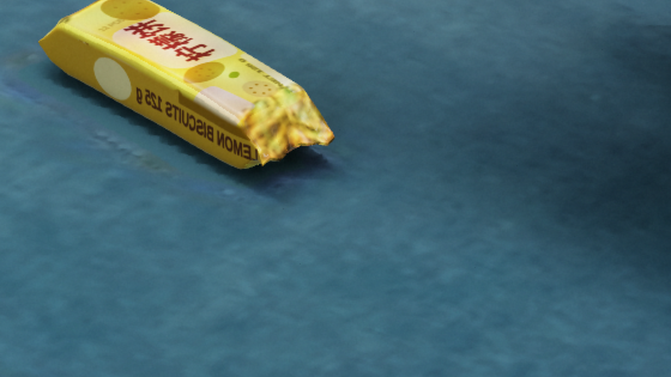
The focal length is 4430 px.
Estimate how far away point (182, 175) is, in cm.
284.4
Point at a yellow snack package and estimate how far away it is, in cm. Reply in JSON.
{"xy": [149, 43], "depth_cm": 288.7}
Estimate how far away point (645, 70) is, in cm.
296.9
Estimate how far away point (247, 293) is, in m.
2.74
